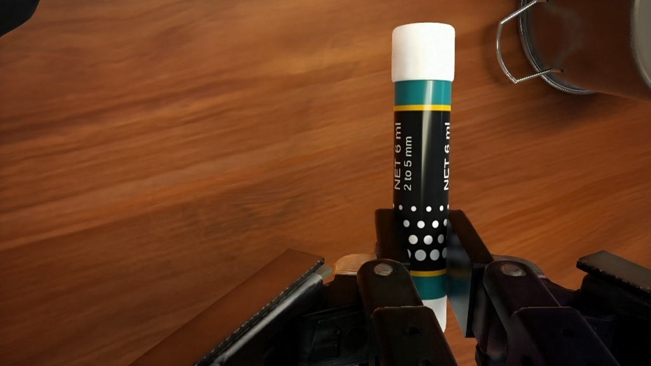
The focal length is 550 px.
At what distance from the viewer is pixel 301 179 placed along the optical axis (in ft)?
0.862

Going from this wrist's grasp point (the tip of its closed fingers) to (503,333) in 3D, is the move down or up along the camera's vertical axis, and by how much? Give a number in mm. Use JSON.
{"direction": "down", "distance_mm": 18}

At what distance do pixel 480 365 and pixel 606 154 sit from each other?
23.1cm

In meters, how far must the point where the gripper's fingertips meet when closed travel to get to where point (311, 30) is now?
0.117

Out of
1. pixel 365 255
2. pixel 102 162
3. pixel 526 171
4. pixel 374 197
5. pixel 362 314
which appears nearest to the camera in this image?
pixel 362 314

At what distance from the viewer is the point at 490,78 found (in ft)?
0.911

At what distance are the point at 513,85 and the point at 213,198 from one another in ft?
0.536

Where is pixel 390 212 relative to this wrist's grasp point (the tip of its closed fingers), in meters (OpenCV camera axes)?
(-0.009, -0.008, -0.008)

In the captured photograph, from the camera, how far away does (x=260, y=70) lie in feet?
0.793

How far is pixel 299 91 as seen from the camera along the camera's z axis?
0.820ft

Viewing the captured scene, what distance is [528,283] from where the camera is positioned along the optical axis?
0.120 meters

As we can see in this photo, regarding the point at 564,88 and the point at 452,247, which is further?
the point at 564,88

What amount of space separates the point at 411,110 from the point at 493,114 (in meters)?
0.145

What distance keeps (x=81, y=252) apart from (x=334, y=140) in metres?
0.125

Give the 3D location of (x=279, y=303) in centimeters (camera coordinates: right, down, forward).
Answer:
(-0.9, 2.4, 11.0)

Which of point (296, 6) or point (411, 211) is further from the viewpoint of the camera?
point (296, 6)

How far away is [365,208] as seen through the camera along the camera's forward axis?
10.93 inches

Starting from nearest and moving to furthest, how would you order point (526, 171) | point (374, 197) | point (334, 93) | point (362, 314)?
point (362, 314)
point (334, 93)
point (374, 197)
point (526, 171)

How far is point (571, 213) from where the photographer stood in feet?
1.050

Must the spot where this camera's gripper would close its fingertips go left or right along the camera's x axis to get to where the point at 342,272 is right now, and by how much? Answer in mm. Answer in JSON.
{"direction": "left", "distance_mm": 24}

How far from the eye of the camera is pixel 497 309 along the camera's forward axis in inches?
4.62

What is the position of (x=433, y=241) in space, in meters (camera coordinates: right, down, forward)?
(0.031, 0.017, 0.158)

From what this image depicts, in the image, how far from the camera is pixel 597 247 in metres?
0.334

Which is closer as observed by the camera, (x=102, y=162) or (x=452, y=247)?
(x=452, y=247)

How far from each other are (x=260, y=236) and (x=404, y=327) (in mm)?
174

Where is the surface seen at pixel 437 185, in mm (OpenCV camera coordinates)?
(32, 1, 157)

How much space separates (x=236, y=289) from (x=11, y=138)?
0.160 m
